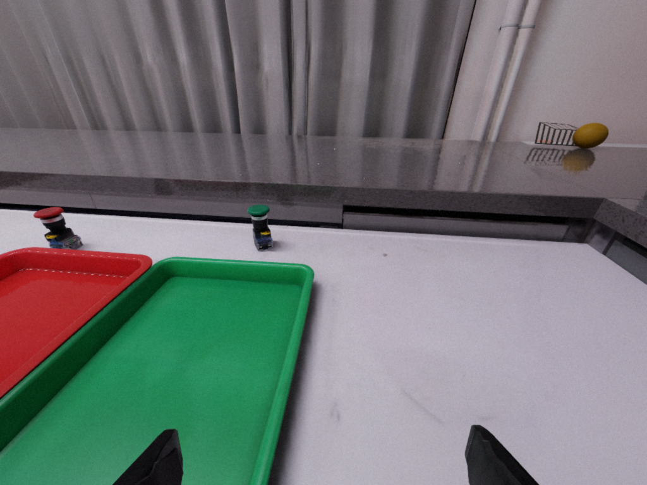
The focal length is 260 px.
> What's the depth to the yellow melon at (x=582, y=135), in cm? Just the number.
81.6
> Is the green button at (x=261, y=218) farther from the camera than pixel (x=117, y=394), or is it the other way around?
green button at (x=261, y=218)
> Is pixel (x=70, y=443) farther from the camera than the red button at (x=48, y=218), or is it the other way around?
red button at (x=48, y=218)
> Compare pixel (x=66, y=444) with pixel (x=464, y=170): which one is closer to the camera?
pixel (x=66, y=444)
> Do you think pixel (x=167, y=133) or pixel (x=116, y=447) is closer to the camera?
pixel (x=116, y=447)
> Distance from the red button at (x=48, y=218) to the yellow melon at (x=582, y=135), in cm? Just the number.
134.8
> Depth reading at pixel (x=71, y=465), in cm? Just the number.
20.8
